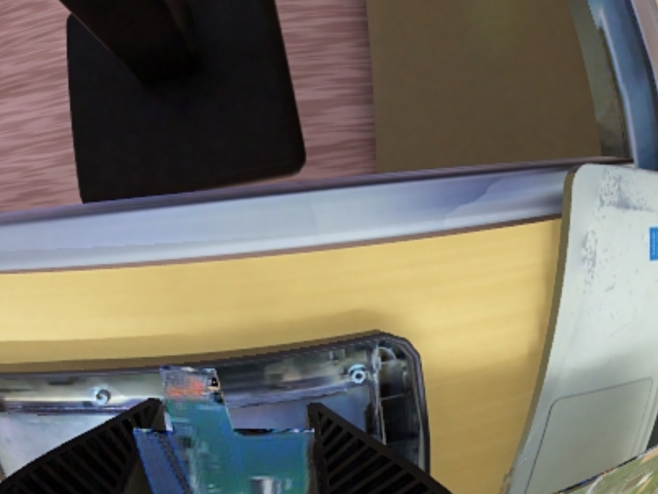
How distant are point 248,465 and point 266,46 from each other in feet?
3.240

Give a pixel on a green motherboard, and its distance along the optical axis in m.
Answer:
(261, 480), 0.076 m

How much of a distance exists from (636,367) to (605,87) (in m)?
0.171

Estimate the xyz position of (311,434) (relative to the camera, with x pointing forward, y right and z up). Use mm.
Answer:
(71, -2, -34)

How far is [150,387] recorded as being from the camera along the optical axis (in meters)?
0.142

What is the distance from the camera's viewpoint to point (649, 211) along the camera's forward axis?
0.521ft

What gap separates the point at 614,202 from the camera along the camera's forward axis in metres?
0.153

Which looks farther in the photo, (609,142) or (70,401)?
(609,142)

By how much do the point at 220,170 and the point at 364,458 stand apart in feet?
2.958

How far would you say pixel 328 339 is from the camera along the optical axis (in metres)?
0.143

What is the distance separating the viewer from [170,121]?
0.889 m

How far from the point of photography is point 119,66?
0.857 metres

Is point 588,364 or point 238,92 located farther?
point 238,92

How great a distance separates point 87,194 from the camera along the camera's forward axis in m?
0.876

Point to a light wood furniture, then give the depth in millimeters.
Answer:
(622,90), 201 millimeters

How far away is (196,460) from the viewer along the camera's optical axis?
0.071 m

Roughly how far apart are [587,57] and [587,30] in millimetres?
19

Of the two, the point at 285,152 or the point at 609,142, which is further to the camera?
the point at 285,152

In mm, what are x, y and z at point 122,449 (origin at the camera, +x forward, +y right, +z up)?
(71, -40, -42)
